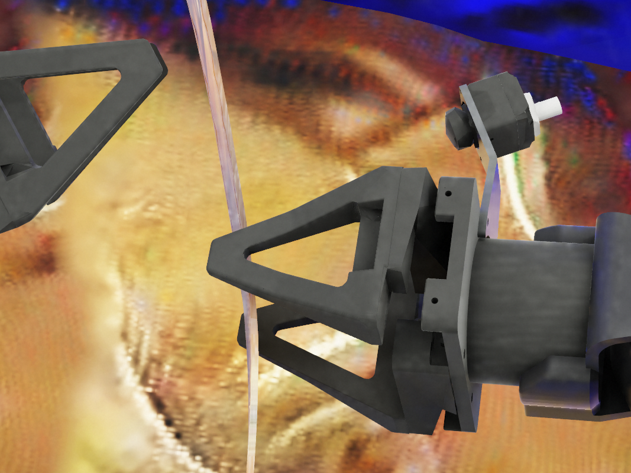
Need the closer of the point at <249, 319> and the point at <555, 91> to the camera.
point at <249, 319>
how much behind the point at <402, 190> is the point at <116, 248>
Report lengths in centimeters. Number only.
36.0
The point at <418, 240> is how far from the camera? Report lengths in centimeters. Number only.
66.6
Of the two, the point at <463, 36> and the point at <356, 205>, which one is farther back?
point at <463, 36>
